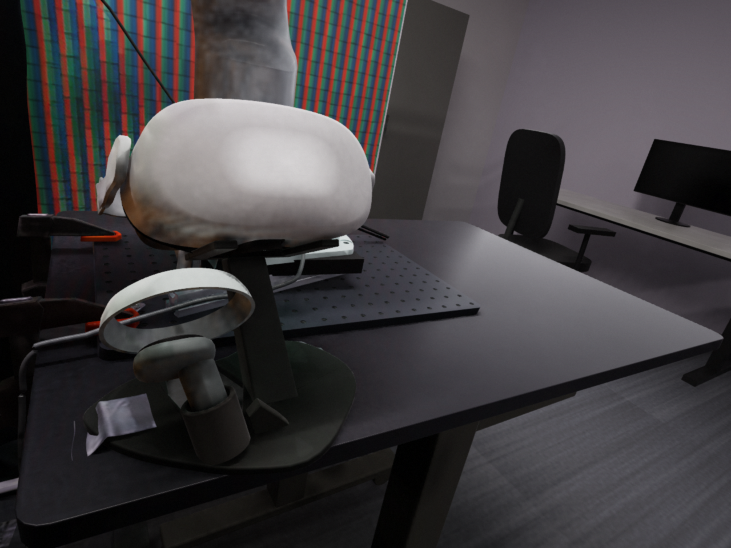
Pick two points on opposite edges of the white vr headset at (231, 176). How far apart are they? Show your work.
Actual size ≈ 19.0 cm
Endpoints: (97, 200), (364, 154)
Apparent size = √((364 − 97)² + (200 − 154)²) = 271 px
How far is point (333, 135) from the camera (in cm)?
30.2
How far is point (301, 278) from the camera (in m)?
0.559
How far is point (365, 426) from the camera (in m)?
0.357
